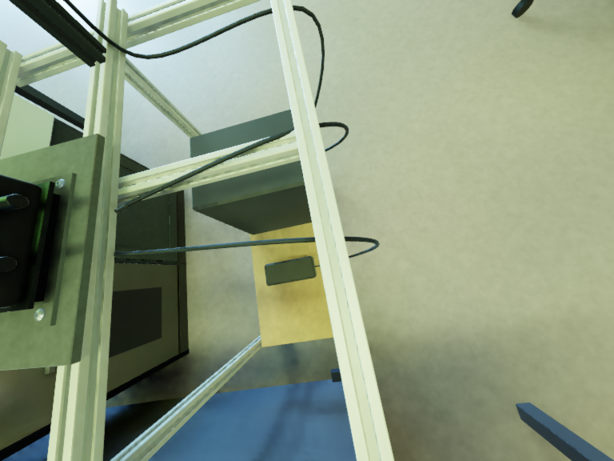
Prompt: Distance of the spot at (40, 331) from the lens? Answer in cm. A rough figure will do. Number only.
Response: 14

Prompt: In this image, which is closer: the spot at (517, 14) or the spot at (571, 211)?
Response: spot at (571, 211)

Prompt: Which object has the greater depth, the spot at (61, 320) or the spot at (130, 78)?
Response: spot at (130, 78)

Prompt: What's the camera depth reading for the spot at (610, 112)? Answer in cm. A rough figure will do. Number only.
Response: 67

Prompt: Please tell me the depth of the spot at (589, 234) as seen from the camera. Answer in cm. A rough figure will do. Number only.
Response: 61

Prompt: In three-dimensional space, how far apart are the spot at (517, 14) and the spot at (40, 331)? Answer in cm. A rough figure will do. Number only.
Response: 157

